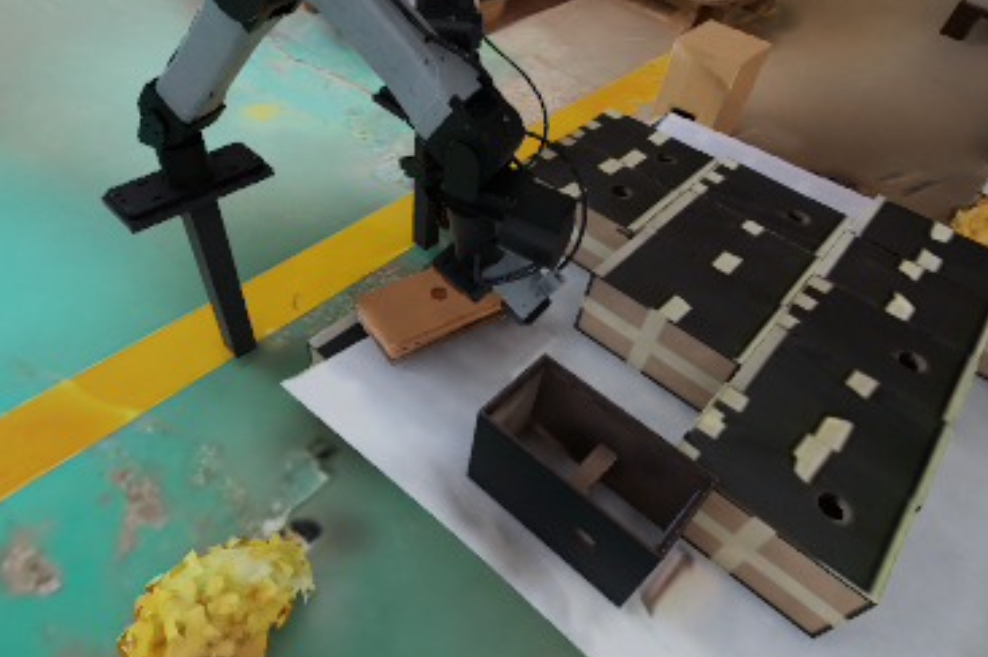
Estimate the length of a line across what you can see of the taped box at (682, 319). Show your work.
Real size: about 21.5 cm
Edges: (600, 264), (745, 362)
Size in pixels = sqrt((745 - 600)^2 + (362 - 264)^2) = 175 px
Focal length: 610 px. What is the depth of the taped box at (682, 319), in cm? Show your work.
Distance = focal length * real size / size in pixels = 610 * 21.5 / 175 = 74.9 cm
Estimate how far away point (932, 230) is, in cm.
92.4
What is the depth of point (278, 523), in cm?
90.8
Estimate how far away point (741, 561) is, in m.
0.63
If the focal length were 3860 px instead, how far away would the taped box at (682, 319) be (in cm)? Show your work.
Distance = focal length * real size / size in pixels = 3860 * 21.5 / 175 = 474.2 cm
